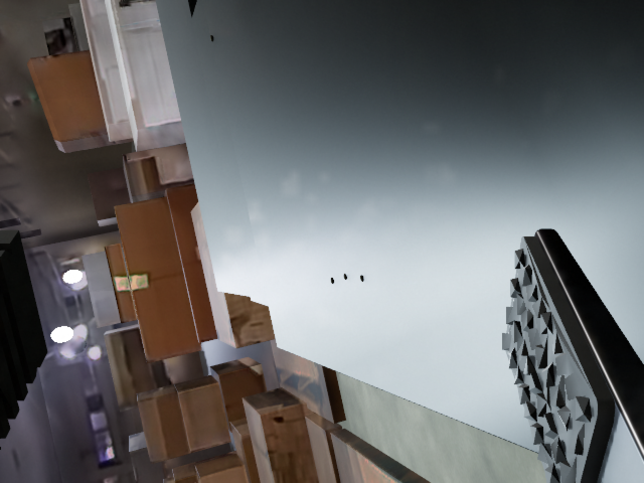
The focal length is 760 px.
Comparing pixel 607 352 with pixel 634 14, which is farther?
pixel 634 14

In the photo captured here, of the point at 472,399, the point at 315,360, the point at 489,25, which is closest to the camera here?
the point at 489,25

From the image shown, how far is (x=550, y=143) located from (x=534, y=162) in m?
0.012

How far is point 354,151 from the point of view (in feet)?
1.359

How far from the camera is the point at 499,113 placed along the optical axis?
259 mm

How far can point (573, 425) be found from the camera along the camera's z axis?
3.66 inches

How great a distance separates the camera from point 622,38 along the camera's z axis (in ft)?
0.635

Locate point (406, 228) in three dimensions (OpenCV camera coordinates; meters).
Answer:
(0.040, -0.006, 0.365)

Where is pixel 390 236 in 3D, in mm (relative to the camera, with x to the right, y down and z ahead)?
(35, -2, 387)

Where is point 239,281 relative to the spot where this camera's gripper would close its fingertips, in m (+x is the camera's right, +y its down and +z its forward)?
(-0.106, 0.047, 0.936)

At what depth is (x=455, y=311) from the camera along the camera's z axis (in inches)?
12.95

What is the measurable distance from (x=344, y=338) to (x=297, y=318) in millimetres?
141

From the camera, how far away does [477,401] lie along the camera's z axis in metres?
0.326

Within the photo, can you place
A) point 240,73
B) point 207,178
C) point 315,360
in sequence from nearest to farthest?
1. point 315,360
2. point 240,73
3. point 207,178

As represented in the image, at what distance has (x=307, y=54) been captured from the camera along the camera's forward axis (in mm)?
462

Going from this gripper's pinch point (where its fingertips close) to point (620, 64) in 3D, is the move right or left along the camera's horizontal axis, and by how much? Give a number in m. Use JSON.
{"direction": "right", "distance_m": 0.086}

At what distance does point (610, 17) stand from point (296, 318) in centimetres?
48.6

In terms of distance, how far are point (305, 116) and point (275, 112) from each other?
84 millimetres

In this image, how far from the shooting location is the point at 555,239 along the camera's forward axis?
0.376 feet

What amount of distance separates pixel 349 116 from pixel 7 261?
0.312m

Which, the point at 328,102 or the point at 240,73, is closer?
the point at 328,102

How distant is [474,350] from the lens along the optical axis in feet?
1.044

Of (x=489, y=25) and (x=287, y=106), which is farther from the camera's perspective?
(x=287, y=106)

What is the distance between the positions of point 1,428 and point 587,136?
0.560ft

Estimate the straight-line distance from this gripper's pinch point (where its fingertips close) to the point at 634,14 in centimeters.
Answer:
12.5

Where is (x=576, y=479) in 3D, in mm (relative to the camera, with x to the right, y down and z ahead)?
(31, 29, 93)

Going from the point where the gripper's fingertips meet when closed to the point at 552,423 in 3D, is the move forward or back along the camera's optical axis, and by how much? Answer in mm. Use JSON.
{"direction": "back", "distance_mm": 23}
